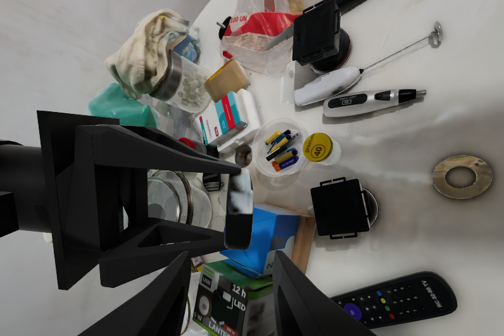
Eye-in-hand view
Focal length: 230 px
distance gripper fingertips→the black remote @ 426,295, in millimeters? About 297 mm
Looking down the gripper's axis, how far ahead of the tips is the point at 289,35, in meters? About 0.418 m
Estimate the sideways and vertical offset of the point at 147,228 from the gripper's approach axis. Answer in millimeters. Left by 65 mm, down by 25 mm
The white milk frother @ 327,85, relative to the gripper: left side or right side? Right
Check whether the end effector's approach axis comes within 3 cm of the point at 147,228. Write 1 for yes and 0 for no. 0
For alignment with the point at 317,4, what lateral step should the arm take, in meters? Right by 0.110 m
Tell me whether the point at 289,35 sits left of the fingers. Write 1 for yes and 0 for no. 0
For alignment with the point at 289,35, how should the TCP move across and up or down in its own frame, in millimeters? Right by 88 mm, up by 128 mm
